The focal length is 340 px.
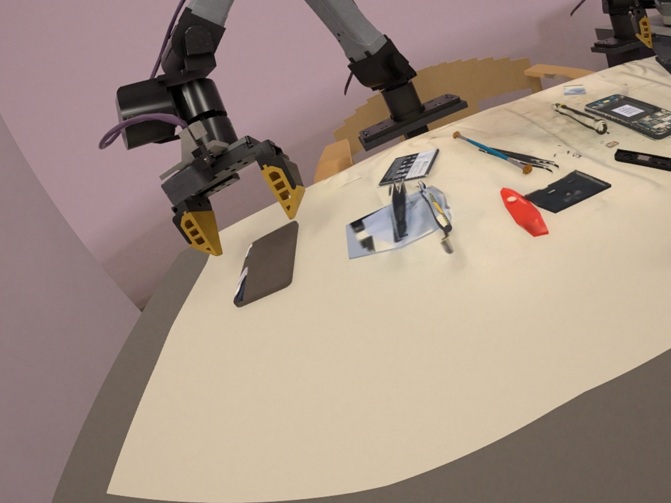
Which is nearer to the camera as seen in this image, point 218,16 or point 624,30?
point 218,16

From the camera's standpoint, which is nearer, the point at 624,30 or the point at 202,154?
the point at 202,154

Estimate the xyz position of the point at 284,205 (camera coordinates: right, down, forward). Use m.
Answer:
(-0.054, -0.048, 0.355)

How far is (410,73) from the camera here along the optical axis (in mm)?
528

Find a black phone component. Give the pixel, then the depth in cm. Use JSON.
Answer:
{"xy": [635, 160], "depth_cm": 21.7}

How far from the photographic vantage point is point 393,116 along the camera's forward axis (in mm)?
587

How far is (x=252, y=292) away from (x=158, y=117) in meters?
0.194

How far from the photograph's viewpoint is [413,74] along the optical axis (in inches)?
20.95

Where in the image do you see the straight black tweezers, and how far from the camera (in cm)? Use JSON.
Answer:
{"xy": [403, 198], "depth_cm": 35.4}

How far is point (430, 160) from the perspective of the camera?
405mm

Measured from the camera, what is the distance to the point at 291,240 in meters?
0.394

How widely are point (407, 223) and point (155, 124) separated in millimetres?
284

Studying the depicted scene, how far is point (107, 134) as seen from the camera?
10.71 inches

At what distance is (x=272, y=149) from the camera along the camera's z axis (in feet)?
1.083

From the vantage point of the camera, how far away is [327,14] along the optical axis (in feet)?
1.476

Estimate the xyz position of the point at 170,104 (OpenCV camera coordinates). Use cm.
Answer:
(-18.1, -16.1, 32.0)

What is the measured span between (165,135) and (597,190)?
43.2 centimetres

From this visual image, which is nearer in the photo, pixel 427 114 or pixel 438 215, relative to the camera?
pixel 438 215

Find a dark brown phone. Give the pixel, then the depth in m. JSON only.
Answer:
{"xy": [263, 257], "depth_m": 0.393}

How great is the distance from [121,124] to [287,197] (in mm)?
196

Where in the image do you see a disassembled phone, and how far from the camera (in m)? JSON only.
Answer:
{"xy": [658, 122], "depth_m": 0.231}

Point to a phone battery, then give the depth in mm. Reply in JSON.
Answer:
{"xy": [396, 173], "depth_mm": 421}
